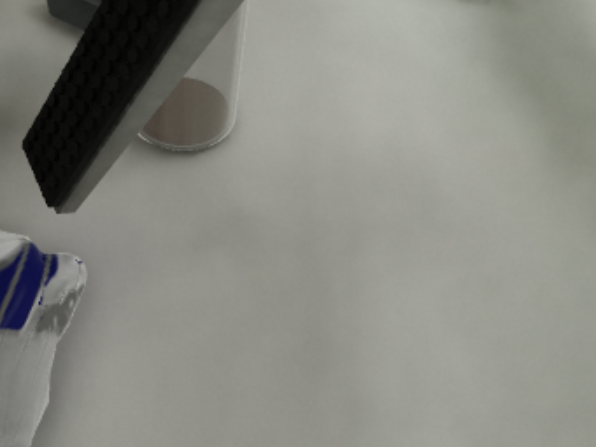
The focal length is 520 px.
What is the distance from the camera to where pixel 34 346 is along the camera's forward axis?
0.22 metres

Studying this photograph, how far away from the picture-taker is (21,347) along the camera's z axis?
0.21 metres

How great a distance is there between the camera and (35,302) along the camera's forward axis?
22.2cm

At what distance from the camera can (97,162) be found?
0.12 metres

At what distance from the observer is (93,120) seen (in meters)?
0.11

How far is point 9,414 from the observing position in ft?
0.67

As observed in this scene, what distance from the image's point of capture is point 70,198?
0.408ft

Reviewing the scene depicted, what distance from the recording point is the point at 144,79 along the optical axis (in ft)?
0.34
